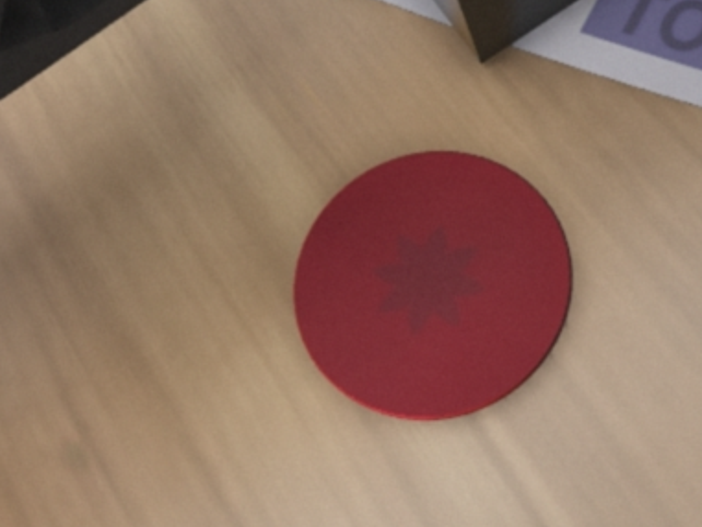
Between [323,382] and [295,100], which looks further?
[295,100]

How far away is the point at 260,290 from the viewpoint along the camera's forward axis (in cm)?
38.9

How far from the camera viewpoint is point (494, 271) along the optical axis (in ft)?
1.204

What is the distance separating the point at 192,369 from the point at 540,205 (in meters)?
0.127

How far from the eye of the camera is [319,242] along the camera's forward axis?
38.6cm

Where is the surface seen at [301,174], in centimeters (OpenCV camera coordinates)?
(-1.7, -3.1, 40.0)

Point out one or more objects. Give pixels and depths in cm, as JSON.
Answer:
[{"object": "red round coaster", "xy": [409, 286], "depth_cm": 37.2}]

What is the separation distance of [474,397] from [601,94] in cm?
10.9

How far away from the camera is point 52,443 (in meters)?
0.390

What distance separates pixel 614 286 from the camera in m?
0.359

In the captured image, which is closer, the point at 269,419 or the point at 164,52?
the point at 269,419

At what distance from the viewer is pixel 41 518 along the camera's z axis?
0.382 meters

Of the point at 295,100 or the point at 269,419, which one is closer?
the point at 269,419

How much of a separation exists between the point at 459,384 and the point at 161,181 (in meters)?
0.134

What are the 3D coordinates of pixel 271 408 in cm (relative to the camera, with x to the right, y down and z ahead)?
(-2.6, 4.7, 37.4)

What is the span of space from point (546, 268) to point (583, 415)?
4.7 centimetres

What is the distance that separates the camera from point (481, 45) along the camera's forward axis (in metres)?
0.384

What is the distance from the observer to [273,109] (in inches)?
16.18
